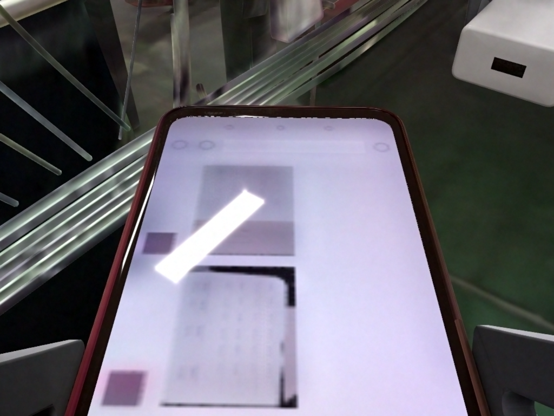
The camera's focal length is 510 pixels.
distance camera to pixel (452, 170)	145.7 cm
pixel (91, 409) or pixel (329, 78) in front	pixel (91, 409)
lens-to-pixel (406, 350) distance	10.4 cm
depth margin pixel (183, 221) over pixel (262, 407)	3.5 cm
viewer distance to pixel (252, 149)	15.2 cm
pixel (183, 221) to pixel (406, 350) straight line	6.2 cm
